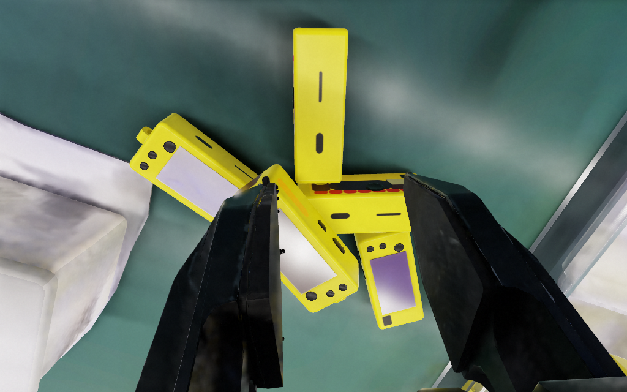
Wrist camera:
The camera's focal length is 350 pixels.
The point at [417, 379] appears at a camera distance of 25 cm.
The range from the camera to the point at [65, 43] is 15 cm.
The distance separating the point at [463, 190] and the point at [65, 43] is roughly 16 cm.
